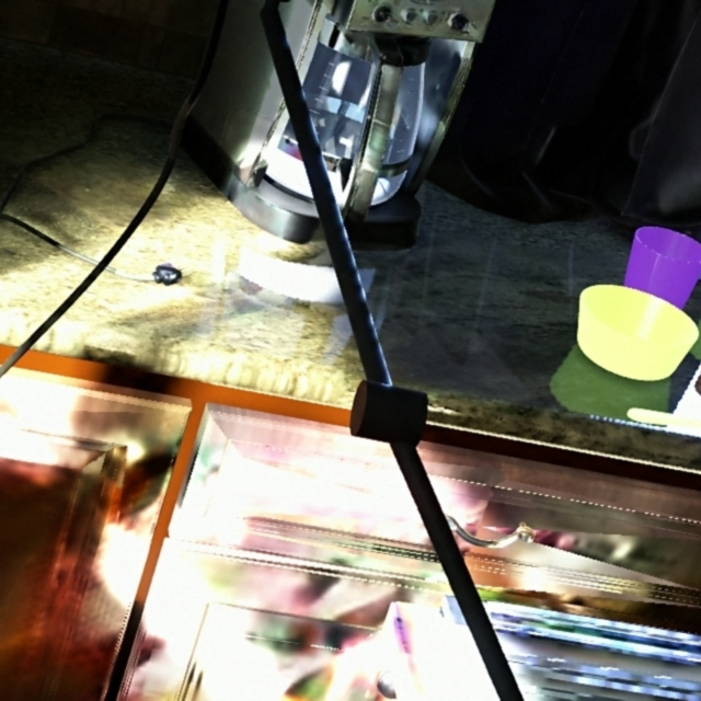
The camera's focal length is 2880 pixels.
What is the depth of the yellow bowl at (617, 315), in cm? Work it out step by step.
Physical span ≈ 10.9 cm
Opposite edges: (579, 316), (687, 352)
Apparent span = √((687 − 579)² + (352 − 316)²) = 114 px
Distance from the camera = focal length × physical span ÷ apparent span = 2880 × 10.9 ÷ 114 = 275.4 cm
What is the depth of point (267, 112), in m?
2.763
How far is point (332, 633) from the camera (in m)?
2.715
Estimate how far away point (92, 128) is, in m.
2.863
